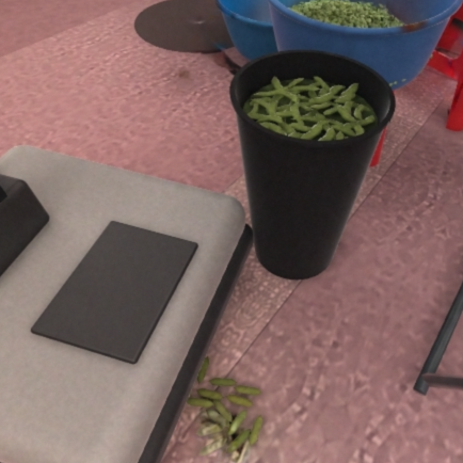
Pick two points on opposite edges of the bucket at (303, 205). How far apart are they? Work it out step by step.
Real span ≈ 20.3 cm
Edges: (239, 135), (360, 186)
Span in pixels = √((360 − 239)² + (186 − 135)²) = 131 px
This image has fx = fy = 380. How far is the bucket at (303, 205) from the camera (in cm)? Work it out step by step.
Distance = focal length × real span / span in pixels = 380 × 20.3 / 131 = 58.9 cm
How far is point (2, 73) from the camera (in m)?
1.175
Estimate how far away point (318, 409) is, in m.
0.650
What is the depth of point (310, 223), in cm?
62.8
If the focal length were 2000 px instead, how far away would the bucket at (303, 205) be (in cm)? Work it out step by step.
Distance = focal length × real span / span in pixels = 2000 × 20.3 / 131 = 309.9 cm
